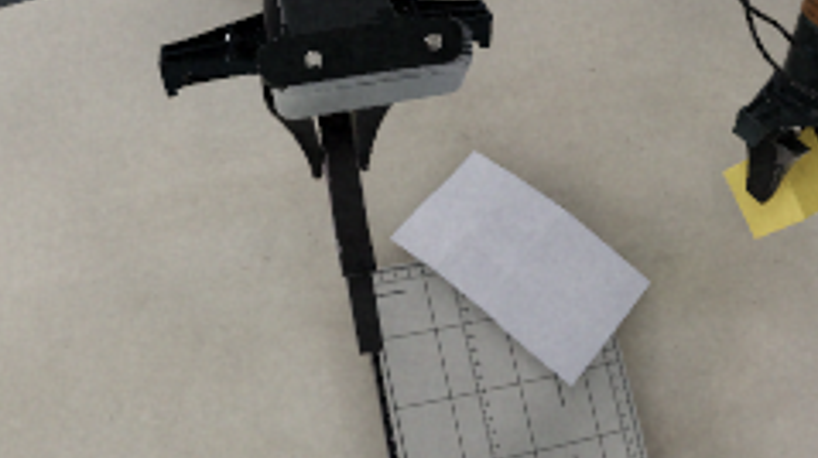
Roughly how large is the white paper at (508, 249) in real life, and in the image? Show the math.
True size: about 17.0 cm
Opposite edges: (438, 191), (612, 334)
Size in the image = sqrt((612 - 438)^2 + (334 - 191)^2) = 225 px
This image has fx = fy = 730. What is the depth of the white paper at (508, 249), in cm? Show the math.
Depth = focal length * true size / size in the image = 730 * 17.0 / 225 = 55.2 cm
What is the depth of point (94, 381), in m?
0.531
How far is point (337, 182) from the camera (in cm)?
38.4
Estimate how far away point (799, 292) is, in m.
0.574
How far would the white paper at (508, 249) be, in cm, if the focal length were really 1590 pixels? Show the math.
Depth = focal length * true size / size in the image = 1590 * 17.0 / 225 = 120.1 cm
